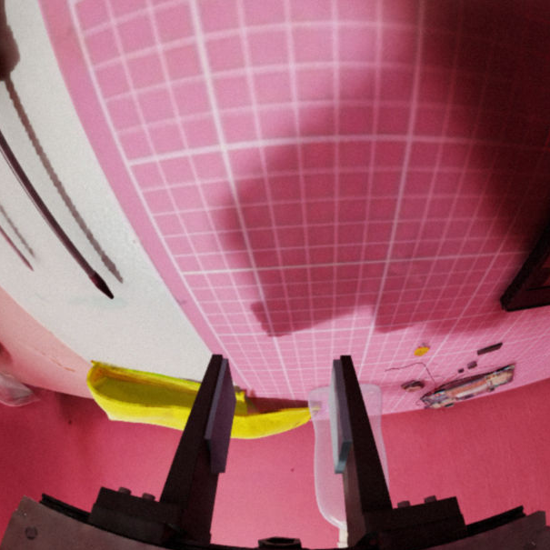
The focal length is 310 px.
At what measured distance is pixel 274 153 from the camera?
0.079 metres

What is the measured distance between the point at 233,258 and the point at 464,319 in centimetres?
12.6

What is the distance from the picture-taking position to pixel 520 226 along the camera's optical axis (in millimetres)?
94

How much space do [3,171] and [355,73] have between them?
122 mm

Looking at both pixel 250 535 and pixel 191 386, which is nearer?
pixel 191 386

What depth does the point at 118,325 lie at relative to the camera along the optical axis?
0.527 feet

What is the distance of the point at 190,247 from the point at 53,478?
1.469 ft

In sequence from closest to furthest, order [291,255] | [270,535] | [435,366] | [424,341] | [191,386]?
[291,255] → [424,341] → [435,366] → [191,386] → [270,535]

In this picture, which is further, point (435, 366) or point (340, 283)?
point (435, 366)

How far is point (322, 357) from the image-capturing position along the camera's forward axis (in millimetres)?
179

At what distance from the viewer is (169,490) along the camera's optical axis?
0.238 feet

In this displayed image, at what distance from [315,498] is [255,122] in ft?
1.130

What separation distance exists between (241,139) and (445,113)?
0.055 metres

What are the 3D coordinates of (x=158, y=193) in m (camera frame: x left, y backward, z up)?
(0.036, -0.090, 0.025)

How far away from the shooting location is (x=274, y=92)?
6.6 centimetres

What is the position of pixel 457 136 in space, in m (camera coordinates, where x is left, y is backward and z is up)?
(-0.050, -0.070, 0.038)

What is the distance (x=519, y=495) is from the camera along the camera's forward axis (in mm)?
216

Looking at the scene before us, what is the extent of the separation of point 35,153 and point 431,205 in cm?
13.2

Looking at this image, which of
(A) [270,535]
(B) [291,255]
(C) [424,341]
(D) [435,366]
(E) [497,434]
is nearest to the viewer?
(B) [291,255]

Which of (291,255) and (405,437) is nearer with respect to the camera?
(291,255)

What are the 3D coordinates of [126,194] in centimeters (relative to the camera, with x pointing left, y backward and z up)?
(4.7, -9.0, 2.5)

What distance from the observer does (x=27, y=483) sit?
11.20 inches

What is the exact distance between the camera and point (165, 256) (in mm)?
112
